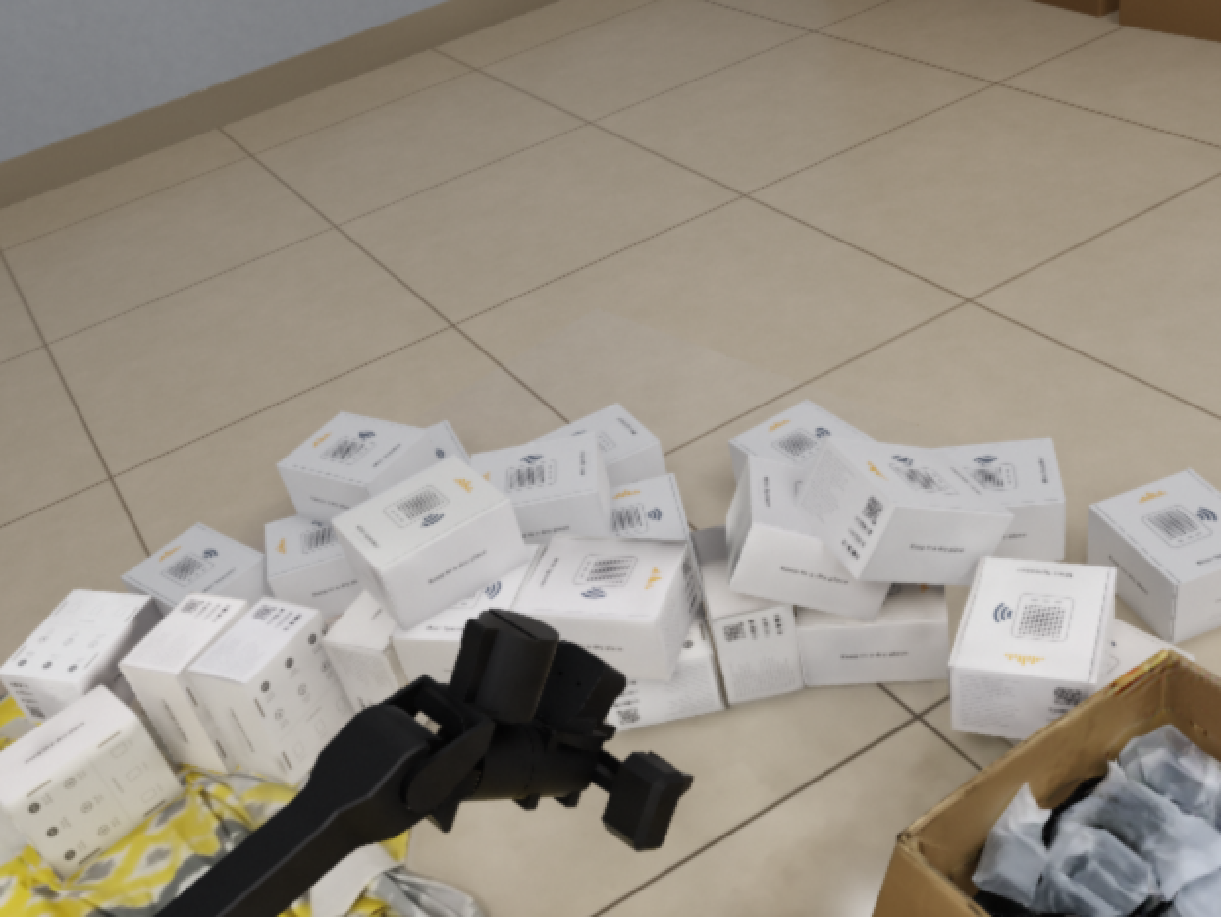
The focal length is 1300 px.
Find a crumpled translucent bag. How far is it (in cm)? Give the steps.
Position in the image: (1139, 813)
Edges: (1099, 785), (1202, 877)
Size in the image = sqrt((1202 - 1099)^2 + (877 - 785)^2) = 138 px
True size ≈ 10.9 cm
Depth = focal length * true size / size in the image = 1300 * 10.9 / 138 = 102.7 cm
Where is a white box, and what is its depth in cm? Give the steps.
Position in the image: (1178, 544)
Edges: (1157, 481), (1214, 627)
Size in the image = sqrt((1214 - 1157)^2 + (627 - 481)^2) = 157 px
True size ≈ 18.0 cm
Depth = focal length * true size / size in the image = 1300 * 18.0 / 157 = 149.0 cm
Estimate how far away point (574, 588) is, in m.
1.379
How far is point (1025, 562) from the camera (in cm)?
127.6
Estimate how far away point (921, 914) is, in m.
1.017
